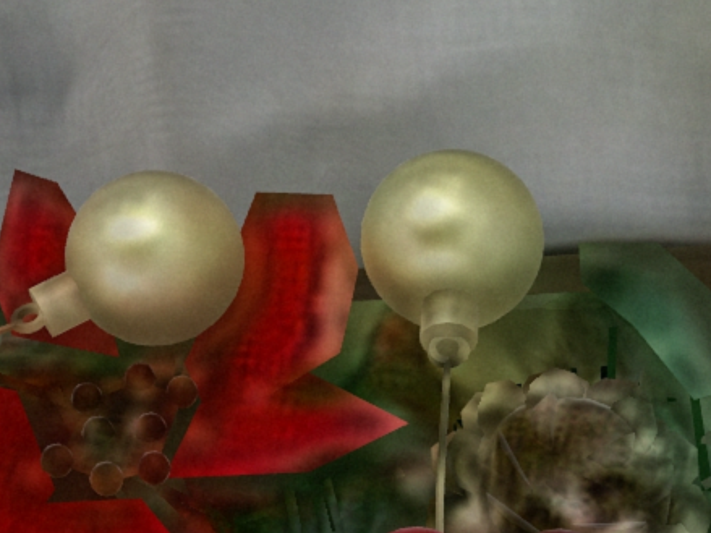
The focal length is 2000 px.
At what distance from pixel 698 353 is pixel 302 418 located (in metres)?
0.05

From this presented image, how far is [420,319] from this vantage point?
26.0 centimetres

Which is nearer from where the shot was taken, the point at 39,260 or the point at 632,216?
the point at 39,260

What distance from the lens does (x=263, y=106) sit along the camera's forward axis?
0.38m

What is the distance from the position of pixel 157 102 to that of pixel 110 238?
11.3 centimetres

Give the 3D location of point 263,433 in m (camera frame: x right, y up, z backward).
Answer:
(-0.012, -0.021, -0.257)

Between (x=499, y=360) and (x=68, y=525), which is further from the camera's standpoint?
(x=499, y=360)

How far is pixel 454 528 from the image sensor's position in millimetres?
255

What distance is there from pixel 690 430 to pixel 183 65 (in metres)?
0.13

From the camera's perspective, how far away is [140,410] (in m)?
0.26

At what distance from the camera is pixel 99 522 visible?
24.4 cm

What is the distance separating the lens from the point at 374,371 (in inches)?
10.62

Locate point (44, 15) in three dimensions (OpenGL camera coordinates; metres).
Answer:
(-0.060, 0.049, -0.391)

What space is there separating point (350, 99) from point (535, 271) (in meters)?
0.13

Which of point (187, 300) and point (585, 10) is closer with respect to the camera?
point (187, 300)

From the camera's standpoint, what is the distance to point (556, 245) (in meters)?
0.41

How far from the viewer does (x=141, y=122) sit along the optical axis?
37.4 centimetres

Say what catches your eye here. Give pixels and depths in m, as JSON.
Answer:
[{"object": "green ribbon", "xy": [698, 366], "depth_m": 0.249}]
